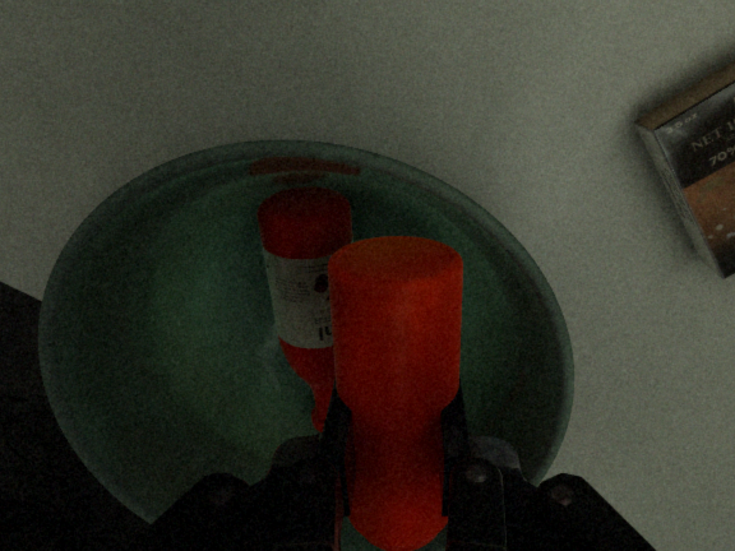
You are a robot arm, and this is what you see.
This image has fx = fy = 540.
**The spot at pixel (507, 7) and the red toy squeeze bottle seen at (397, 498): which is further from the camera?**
The spot at pixel (507, 7)

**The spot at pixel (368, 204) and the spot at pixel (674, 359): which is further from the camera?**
The spot at pixel (674, 359)

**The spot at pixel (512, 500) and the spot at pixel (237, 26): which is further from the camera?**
The spot at pixel (237, 26)

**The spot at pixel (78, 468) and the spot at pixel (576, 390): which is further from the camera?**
The spot at pixel (78, 468)

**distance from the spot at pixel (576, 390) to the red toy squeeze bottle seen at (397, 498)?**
About 0.152 metres

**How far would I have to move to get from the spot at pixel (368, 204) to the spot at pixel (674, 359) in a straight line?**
About 0.171 metres

